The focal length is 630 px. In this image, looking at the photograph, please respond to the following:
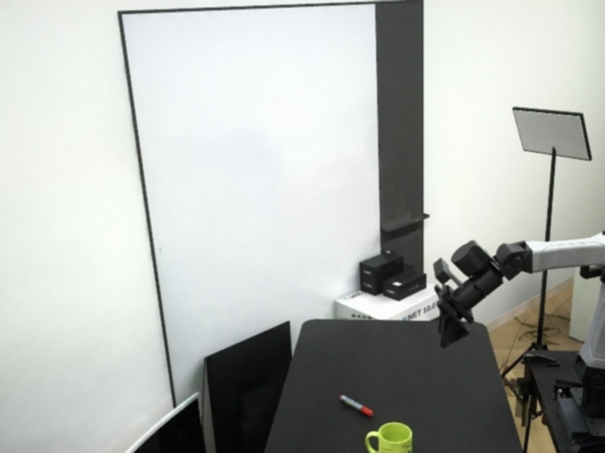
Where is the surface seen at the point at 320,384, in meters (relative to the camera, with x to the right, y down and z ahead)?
(0.060, 0.511, 2.035)

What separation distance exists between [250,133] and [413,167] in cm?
99.9

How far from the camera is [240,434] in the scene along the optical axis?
2696mm

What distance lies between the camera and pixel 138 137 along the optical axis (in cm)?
214.6

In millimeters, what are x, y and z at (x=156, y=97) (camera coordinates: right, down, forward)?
(-501, -443, 2162)

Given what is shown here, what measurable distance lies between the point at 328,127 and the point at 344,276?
70.9 cm

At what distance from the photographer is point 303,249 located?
274.2 centimetres

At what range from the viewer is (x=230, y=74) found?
233.0cm

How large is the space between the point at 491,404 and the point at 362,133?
1.372 m

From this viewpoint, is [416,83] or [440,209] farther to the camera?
[440,209]

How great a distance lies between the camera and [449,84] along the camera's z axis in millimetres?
3153

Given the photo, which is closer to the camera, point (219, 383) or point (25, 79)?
point (25, 79)

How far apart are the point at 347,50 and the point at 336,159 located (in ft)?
1.528

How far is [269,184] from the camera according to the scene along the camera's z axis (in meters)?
2.551

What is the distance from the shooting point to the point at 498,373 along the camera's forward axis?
80.42 inches

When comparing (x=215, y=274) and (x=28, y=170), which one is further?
(x=215, y=274)

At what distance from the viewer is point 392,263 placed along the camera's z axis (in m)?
2.974
